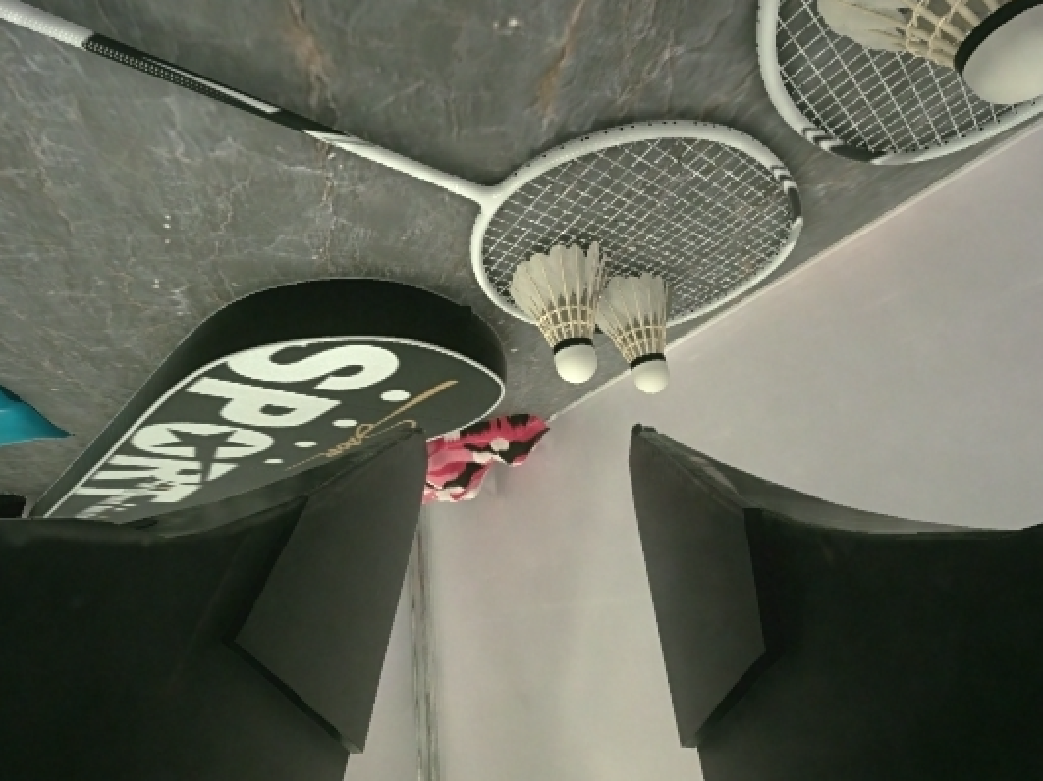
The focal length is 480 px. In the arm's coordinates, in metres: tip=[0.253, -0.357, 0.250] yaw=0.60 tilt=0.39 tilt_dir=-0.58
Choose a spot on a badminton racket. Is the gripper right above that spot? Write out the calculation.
Badminton racket: pixel (46, 22)
Spot straight below the gripper: (467, 35)
Gap right in the image: about -0.134 m
Gap up in the image: about 0.025 m
Image right, in the arm's axes = (cos(yaw), sin(yaw)) = (cos(0.60), sin(0.60)) = (0.825, 0.565)
Image up, in the arm's axes = (-sin(yaw), cos(yaw)) = (-0.565, 0.825)
Move = gap right * image right + gap up * image up = -0.134 * (0.825, 0.565) + 0.025 * (-0.565, 0.825) = (-0.125, -0.055) m
Target = tip + move = (0.253, -0.357) + (-0.125, -0.055) = (0.128, -0.412) m
Length of the move = sqrt((-0.125)^2 + (-0.055)^2) = 0.137 m
Lined up (within 0.02 m)? 0.137 >= 0.02, so no
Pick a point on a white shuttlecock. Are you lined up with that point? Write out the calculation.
White shuttlecock: pixel (1040, 22)
Spot straight below the gripper: (467, 35)
Gap right in the image: about 0.165 m
Gap up in the image: about 0.034 m
Image right, in the arm's axes = (cos(yaw), sin(yaw)) = (cos(0.60), sin(0.60)) = (0.825, 0.565)
Image up, in the arm's axes = (-sin(yaw), cos(yaw)) = (-0.565, 0.825)
Move = gap right * image right + gap up * image up = 0.165 * (0.825, 0.565) + 0.034 * (-0.565, 0.825) = (0.117, 0.121) m
Target = tip + move = (0.253, -0.357) + (0.117, 0.121) = (0.370, -0.236) m
Length of the move = sqrt(0.117^2 + 0.121^2) = 0.168 m
Lined up (within 0.02 m)? 0.168 >= 0.02, so no
